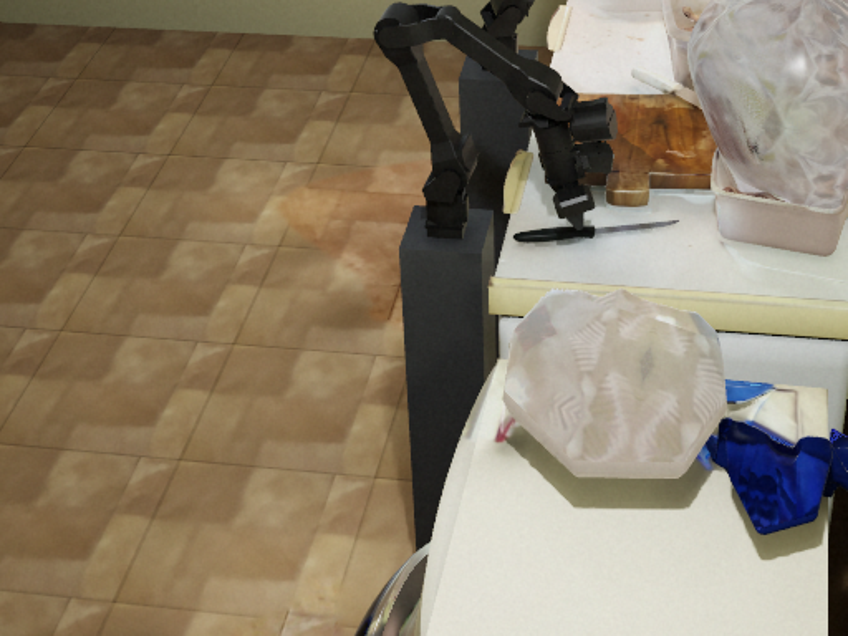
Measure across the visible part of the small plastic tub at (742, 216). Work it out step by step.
True span ≈ 21.8 cm
Edges: (712, 191), (842, 229)
Span in pixels = √((842 - 712)² + (229 - 191)²) = 135 px
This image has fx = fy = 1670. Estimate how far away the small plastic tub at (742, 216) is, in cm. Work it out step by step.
Depth = focal length · true span / span in pixels = 1670 · 21.8 / 135 = 269.7 cm
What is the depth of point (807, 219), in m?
2.68
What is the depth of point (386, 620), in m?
2.31
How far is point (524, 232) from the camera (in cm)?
278.3
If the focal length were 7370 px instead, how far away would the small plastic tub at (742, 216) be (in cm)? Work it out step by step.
Depth = focal length · true span / span in pixels = 7370 · 21.8 / 135 = 1190.1 cm
